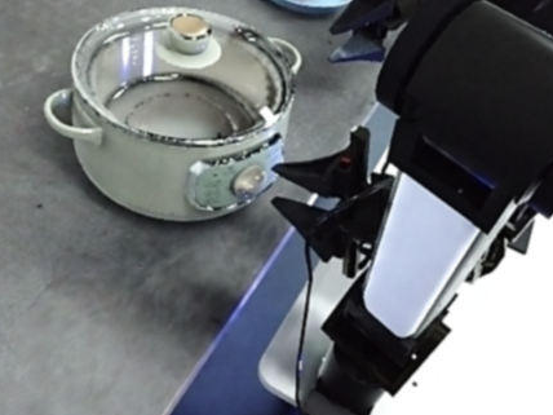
For the log: distance between the green steamer @ (219, 179) and the clear glass lid @ (145, 62)? Give it in mm. Leave out the unit. -> 139
how far point (474, 32) from point (246, 14)
Give it in mm. Leave out the unit. -> 785
please estimate depth for the green steamer @ (219, 179)
Give it in mm. Leave out the unit. -> 552
ok so point (31, 397) and point (200, 396), which one is further away from the camera in this shot -> point (200, 396)
